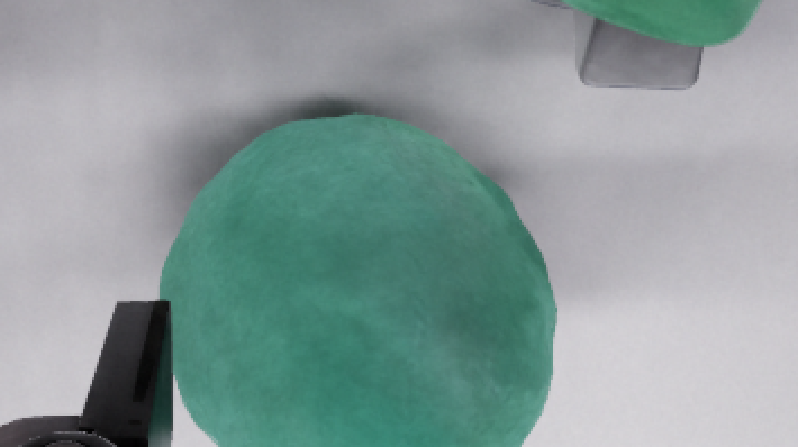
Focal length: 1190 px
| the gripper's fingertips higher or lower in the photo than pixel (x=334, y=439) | Higher. |
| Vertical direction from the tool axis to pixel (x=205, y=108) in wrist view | Up. |
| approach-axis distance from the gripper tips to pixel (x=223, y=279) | 14 mm. |
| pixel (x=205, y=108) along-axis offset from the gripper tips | 54 mm. |
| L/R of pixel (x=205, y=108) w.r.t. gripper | Left. |
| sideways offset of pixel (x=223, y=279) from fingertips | 37 mm to the left. |
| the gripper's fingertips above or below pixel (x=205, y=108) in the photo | Below. |
